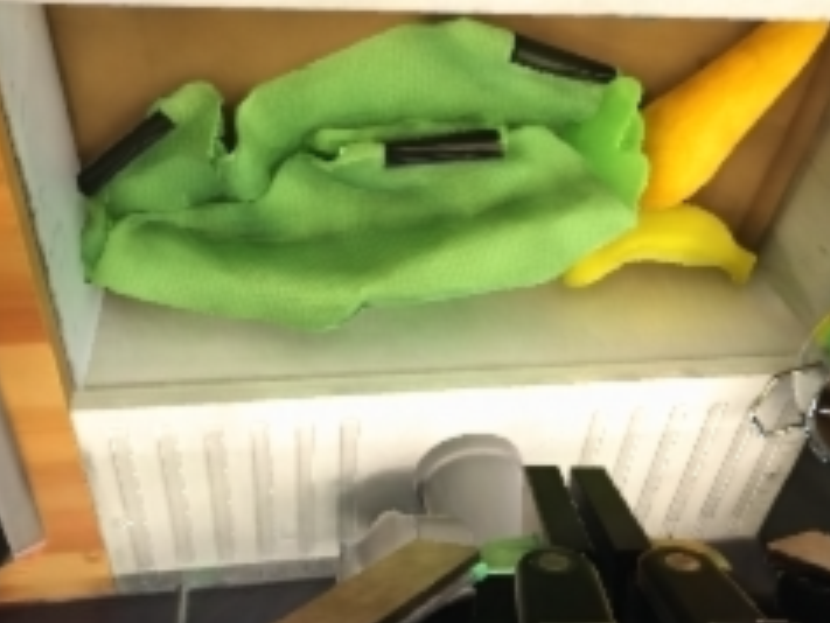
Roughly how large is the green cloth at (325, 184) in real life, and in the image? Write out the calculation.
True size: about 20.4 cm
Edges: (80, 238), (563, 133)
Apparent size = sqrt((563 - 80)^2 + (238 - 133)^2) = 494 px
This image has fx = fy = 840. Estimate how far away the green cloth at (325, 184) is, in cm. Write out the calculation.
Depth = focal length * true size / apparent size = 840 * 20.4 / 494 = 34.7 cm
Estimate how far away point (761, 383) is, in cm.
36.6
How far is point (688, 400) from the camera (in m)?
0.366
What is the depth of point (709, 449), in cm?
39.0
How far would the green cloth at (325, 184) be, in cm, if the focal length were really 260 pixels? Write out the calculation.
Depth = focal length * true size / apparent size = 260 * 20.4 / 494 = 10.7 cm
